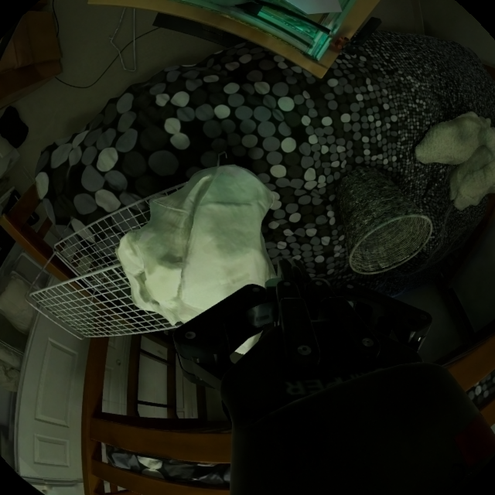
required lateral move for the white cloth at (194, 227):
Left.
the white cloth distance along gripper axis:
12 centimeters.
